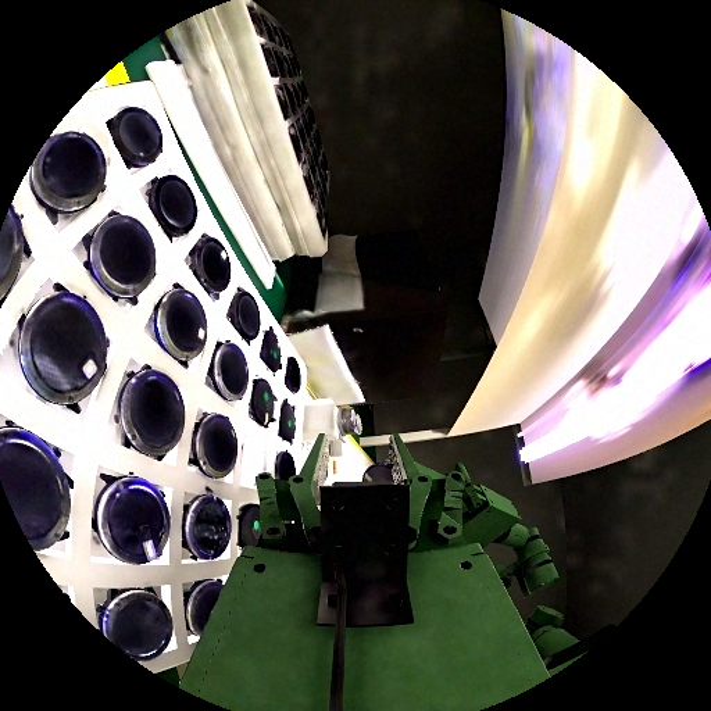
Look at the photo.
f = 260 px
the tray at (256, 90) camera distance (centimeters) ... 17
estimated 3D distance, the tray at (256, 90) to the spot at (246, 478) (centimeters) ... 43
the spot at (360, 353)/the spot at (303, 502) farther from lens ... spot at (360, 353)
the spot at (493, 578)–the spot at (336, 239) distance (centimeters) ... 65
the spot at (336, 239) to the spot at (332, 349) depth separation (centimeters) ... 12
